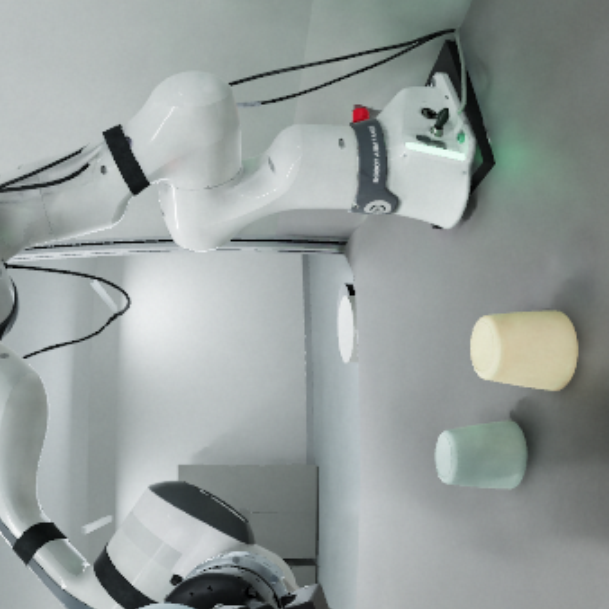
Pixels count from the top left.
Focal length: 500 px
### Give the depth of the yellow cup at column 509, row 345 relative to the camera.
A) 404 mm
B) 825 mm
A

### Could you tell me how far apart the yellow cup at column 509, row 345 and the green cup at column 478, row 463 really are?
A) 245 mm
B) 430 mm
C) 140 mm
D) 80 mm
C

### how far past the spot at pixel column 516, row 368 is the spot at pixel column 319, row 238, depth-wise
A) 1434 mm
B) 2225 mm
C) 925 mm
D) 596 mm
C

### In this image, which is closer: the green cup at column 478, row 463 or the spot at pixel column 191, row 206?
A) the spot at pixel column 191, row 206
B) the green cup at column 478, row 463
B

